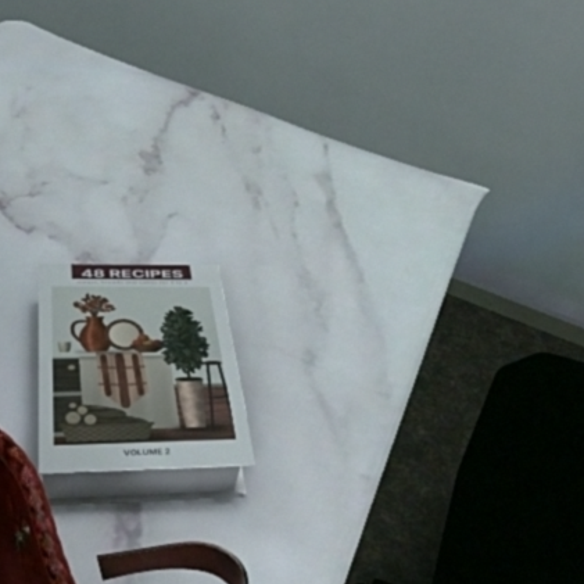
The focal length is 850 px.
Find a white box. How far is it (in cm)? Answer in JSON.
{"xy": [167, 365], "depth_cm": 66.6}
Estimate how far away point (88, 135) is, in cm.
91.6
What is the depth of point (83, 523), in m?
0.62
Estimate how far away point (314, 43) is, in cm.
169.3
